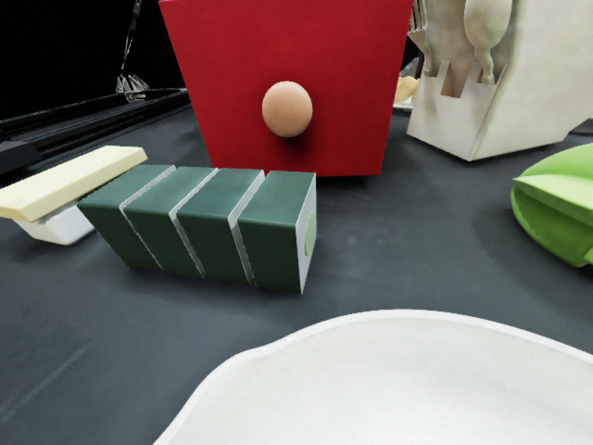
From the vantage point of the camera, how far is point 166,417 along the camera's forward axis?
64 mm

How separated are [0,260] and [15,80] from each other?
42.0cm

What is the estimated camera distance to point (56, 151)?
0.251 m

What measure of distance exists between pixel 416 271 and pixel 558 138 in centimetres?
19.3

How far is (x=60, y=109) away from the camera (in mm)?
377

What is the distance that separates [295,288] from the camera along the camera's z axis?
0.089 m

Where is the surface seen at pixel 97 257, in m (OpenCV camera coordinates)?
(-0.106, 0.019, 0.118)

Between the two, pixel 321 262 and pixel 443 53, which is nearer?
pixel 321 262

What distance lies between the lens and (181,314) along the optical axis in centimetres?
8.9

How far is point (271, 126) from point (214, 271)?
0.241ft

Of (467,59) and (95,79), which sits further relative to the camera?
(95,79)

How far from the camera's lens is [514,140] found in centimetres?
16.2

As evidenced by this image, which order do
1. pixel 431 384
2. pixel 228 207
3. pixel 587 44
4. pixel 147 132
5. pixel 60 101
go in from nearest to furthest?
1. pixel 431 384
2. pixel 228 207
3. pixel 587 44
4. pixel 147 132
5. pixel 60 101

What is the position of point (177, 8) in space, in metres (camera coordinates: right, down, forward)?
(-0.054, -0.096, 0.100)

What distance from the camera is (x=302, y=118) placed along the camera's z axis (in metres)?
0.106

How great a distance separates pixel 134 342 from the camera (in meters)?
0.082

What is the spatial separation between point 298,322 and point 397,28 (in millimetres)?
133

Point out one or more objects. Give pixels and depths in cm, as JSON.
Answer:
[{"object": "toy fork", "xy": [420, 40], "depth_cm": 16.2}, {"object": "toy spoon", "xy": [490, 31], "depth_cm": 11.6}]
